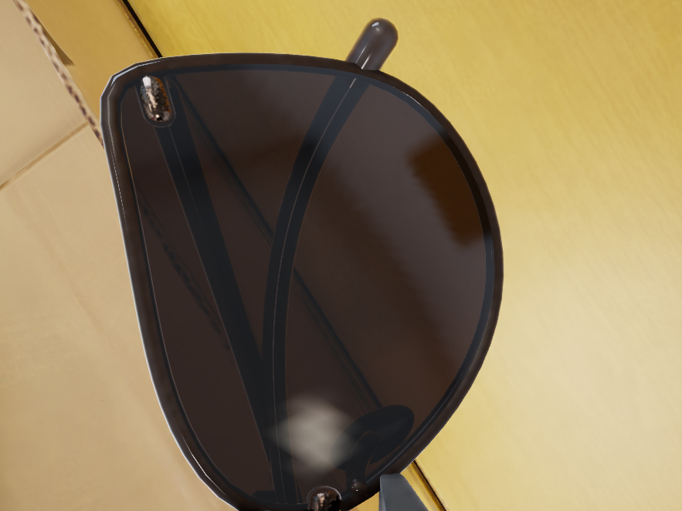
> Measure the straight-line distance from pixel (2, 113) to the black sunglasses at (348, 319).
approximately 9.1 inches
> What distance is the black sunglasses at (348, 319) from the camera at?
approximately 4.1 inches
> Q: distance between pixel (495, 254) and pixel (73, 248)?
approximately 8.2 inches
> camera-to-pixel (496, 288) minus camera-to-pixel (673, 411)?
approximately -5.5 inches
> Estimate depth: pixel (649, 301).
approximately 9.8 inches
